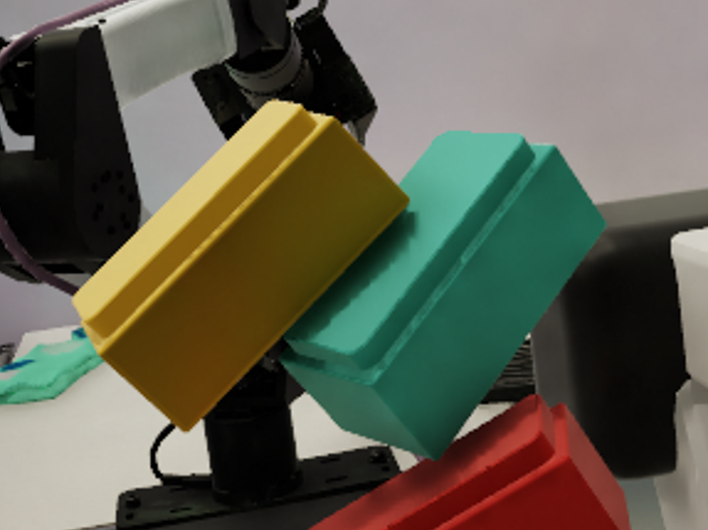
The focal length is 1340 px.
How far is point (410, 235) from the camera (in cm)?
26.6
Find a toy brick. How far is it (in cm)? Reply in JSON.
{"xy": [413, 331], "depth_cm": 25.2}
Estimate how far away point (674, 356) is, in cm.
30.4
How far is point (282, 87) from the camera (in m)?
1.01
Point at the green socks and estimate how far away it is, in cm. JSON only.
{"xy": [70, 358], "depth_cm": 146.8}
